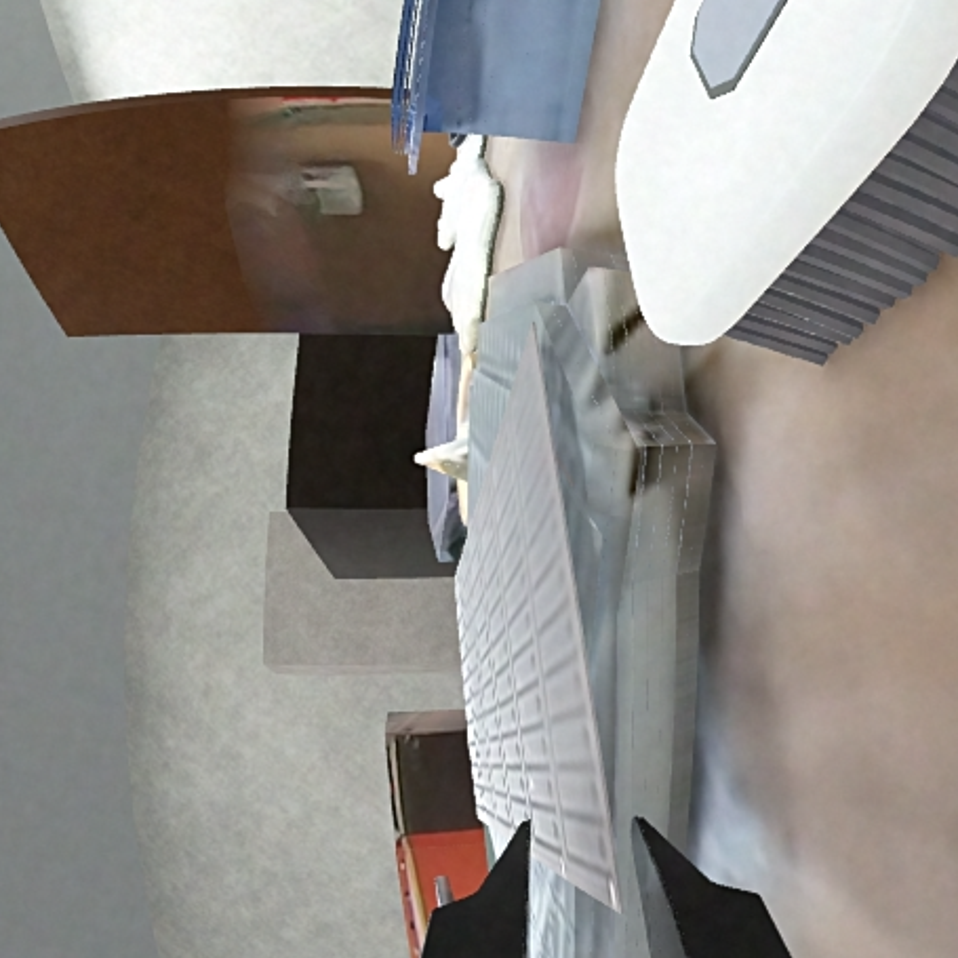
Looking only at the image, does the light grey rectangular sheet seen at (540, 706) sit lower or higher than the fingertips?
In the image, the light grey rectangular sheet seen at (540, 706) appears higher than the fingertips.
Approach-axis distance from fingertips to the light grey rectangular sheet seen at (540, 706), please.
About 3.1 centimeters along the axis.
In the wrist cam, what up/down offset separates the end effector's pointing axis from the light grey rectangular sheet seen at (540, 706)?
Roughly 1.3 centimeters up.
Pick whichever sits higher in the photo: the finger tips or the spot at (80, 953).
In the photo, the finger tips appear higher than the spot at (80, 953).
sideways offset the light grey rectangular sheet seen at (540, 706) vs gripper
Roughly 0.8 centimeters to the left for the light grey rectangular sheet seen at (540, 706).
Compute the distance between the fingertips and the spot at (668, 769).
About 3.5 centimeters straight-line.
